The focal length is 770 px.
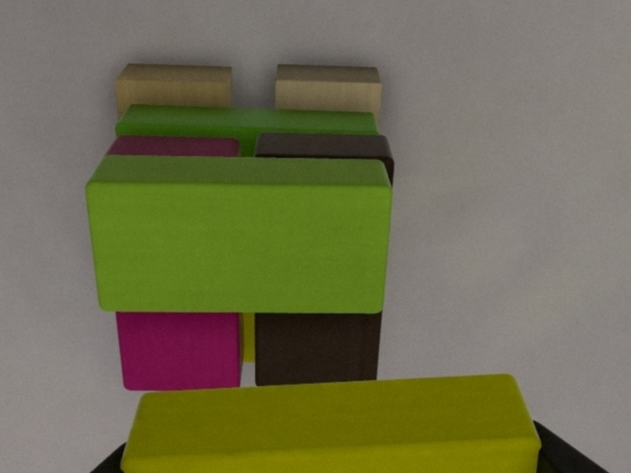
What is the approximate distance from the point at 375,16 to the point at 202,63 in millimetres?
43

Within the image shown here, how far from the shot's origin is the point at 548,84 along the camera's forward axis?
19.2 cm

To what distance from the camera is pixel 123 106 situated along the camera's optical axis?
0.583 feet

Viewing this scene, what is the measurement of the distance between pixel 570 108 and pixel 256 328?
0.096 m

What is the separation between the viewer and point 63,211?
20.5 cm

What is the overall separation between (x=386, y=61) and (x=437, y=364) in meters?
0.092

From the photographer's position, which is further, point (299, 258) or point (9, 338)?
point (9, 338)

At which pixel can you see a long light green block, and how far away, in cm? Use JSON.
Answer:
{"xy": [219, 264], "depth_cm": 14.4}

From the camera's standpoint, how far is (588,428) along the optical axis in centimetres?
24.0

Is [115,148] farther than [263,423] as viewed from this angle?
Yes

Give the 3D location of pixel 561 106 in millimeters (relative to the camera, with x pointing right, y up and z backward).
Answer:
(62, 33, -194)

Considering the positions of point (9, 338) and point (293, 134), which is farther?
point (9, 338)

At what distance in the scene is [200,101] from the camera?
177 mm

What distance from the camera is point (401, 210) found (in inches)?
8.12

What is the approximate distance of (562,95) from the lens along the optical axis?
0.633 feet

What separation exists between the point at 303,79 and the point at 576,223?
86 mm

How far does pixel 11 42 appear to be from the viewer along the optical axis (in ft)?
0.610

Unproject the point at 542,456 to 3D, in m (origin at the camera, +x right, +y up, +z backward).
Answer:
(0.029, -0.028, -0.097)
